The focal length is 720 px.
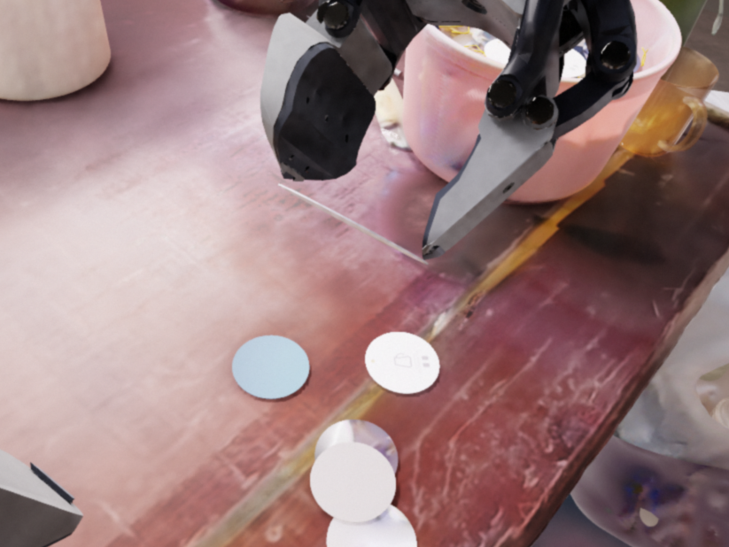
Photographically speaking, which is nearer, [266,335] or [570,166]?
[266,335]

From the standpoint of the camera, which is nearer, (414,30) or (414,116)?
(414,30)

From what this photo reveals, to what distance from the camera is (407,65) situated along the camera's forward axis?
0.624 m

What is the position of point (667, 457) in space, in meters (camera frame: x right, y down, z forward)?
(0.287, 0.175, 0.687)

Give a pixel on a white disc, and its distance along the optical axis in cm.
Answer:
[383, 545], 41.0 cm

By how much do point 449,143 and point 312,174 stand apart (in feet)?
1.253

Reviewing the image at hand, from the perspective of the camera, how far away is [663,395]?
68.7 cm

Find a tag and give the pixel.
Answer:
(405, 360)

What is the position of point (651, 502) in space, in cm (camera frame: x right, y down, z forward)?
(30.8, 24.6, 77.7)

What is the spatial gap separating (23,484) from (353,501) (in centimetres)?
32.7

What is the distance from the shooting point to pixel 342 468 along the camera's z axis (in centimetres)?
43.7

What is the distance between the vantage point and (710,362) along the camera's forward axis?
67.9 cm

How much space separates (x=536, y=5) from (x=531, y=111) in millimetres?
27

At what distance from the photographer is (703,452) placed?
2.164 feet

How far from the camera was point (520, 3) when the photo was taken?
0.198m

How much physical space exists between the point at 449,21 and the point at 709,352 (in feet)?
1.832

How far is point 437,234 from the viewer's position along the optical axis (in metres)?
0.205

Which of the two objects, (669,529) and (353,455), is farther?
(669,529)

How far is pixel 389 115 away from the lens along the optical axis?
69.0 centimetres
